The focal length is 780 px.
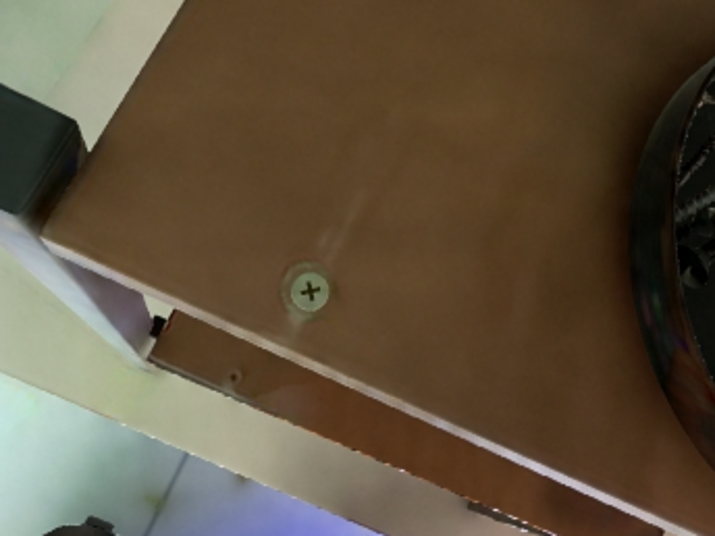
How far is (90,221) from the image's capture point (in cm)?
14.0

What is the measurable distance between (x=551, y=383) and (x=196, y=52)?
0.307 feet

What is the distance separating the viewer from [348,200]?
150 millimetres

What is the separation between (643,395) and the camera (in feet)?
0.510

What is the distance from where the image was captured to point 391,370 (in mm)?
146

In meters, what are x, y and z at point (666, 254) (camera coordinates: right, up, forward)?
(0.059, 0.003, 0.144)

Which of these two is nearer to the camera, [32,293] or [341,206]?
[341,206]

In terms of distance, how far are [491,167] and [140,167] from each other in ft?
0.223

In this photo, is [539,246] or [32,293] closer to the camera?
[539,246]

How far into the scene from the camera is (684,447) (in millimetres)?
155

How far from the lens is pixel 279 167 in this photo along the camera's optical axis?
0.148 meters

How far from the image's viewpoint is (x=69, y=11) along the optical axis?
0.838 m

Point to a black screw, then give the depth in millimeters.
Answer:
(699, 256), 150 millimeters

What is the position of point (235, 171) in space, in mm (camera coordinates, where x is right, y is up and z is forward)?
(-22, 18, 146)

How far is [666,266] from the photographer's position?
0.472 feet

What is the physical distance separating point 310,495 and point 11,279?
1.174 feet

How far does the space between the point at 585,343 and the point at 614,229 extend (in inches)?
1.00
